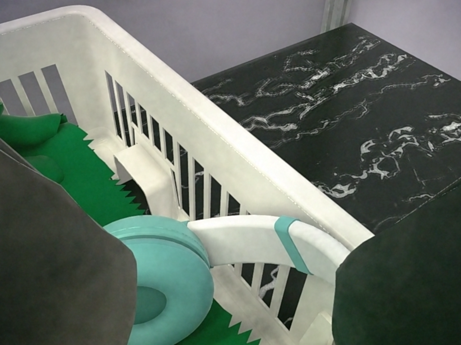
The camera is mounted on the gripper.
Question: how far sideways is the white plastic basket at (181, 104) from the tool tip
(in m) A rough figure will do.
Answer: left by 0.03

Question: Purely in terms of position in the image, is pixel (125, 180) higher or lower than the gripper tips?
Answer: higher

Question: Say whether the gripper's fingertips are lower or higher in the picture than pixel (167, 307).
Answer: higher

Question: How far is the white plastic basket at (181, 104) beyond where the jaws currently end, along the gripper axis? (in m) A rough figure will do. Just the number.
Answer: 0.21

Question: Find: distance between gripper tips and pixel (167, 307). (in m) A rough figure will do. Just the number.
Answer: 0.15

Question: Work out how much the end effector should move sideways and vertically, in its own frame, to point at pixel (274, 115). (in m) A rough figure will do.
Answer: right by 0.05, down by 0.05

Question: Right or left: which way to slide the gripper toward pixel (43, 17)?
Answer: left

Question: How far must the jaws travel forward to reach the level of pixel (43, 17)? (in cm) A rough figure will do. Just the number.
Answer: 31

